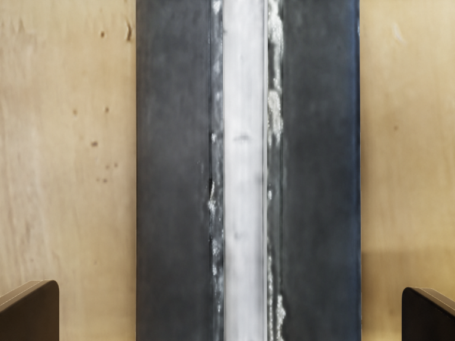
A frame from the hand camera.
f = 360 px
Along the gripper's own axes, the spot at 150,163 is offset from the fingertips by 2.3 cm left, 4.2 cm up and 0.7 cm forward.
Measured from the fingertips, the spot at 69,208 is 6.6 cm away.
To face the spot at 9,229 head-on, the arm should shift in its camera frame up.
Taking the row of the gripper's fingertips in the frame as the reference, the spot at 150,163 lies above it.
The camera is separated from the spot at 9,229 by 12.6 cm.
